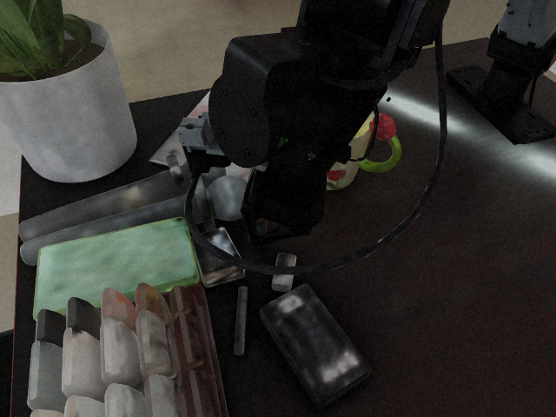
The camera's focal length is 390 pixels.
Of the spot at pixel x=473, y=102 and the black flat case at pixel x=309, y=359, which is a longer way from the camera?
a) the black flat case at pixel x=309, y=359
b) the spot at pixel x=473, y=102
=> b)
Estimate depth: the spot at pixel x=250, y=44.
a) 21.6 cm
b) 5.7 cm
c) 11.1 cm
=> a)
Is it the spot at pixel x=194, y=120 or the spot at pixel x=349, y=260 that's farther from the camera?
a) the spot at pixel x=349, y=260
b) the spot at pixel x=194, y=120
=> b)
